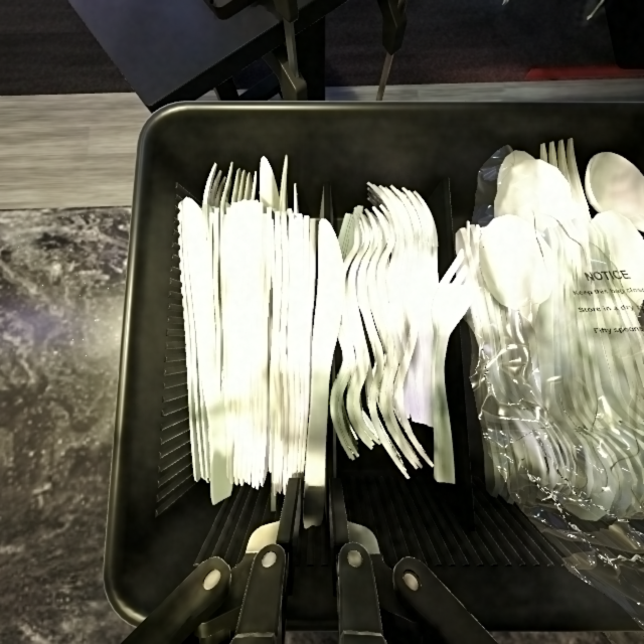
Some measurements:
- the surface at (x=448, y=209) left/right of gripper: right
- the surface at (x=200, y=95) offset from the jaw tips along pointing direction (inches): 6
- offset from gripper axis to the white forks located at (x=408, y=272) (inches; count right and up as positive): +2, +5
- the surface at (x=200, y=95) side relative to gripper (left/right): left
- offset from gripper axis to the surface at (x=27, y=505) (inches; positive means right and up): -9, -2
- Tool tip up/down in camera frame to the surface at (x=448, y=209): up
